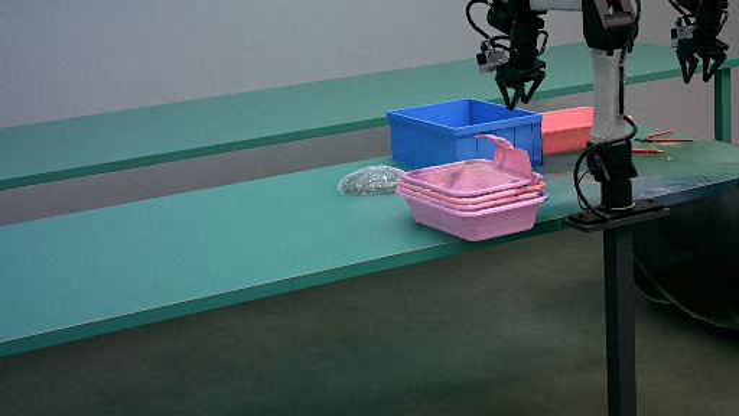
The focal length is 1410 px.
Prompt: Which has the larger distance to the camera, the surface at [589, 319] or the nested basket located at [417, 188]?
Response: The surface at [589, 319] is deeper.

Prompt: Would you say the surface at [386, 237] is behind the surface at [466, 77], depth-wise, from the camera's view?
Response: Nope.

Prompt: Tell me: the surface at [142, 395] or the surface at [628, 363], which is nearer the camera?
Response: The surface at [628, 363] is closer.

